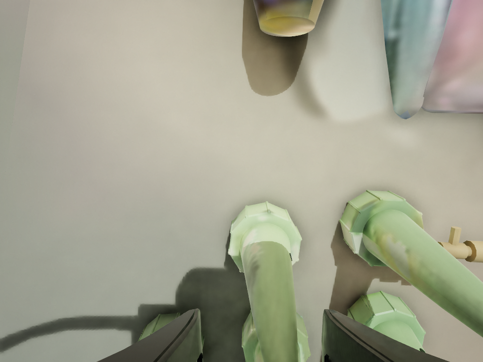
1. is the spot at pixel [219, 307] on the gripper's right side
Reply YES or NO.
NO
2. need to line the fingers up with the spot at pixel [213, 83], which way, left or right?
left
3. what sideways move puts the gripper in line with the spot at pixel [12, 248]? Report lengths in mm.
left 117 millimeters
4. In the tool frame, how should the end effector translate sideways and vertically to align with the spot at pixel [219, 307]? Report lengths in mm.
left 16 millimeters; down 32 millimeters
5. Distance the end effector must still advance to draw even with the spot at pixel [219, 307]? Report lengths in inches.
2.5 inches
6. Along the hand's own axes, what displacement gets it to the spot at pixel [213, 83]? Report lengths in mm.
left 17 millimeters; up 76 millimeters; forward 60 millimeters
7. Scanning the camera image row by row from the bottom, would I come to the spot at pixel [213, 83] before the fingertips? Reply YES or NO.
NO
